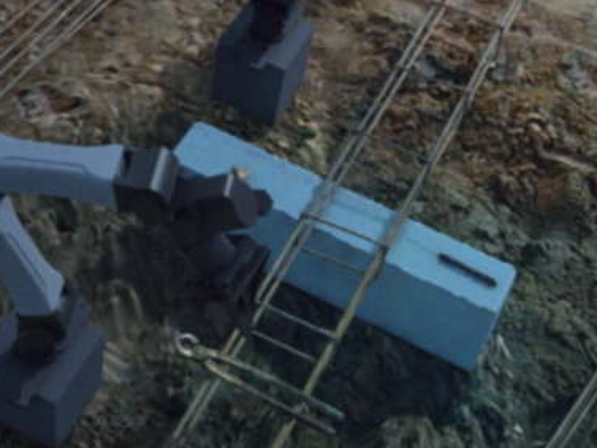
Let me know the depth of the spot at (422, 102). Roughly is fine. Reply in plain English.
=> I'd say 2.4 m.
Tell me the distance from the viewpoint to the light blue rectangular block at (448, 303). Roughly is fine. Reply in plain English.
=> Roughly 1.9 m from the viewpoint.
Which of the spot at (182, 239) and the spot at (539, 439) is at the greater distance from the camera? Reply in plain English.
=> The spot at (539, 439), by depth.
Which one is closer up, the spot at (581, 162) or the spot at (463, 382)? Reply in plain English.
=> It's the spot at (463, 382).
How far is the steel rebar cage at (420, 184) located from the light blue rectangular block at (448, 303)? Roughly is fine. Reply in plain English.
=> roughly 0.2 m
how far away is the steel rebar cage at (420, 184) from the camera in this shot
Roughly is fine. Reply in plain English.
=> Somewhere near 2.0 m.
Would you say the spot at (543, 356) is behind the spot at (466, 60), depth-wise, from the camera's view? Write 1 for yes and 0 for no.
=> 0
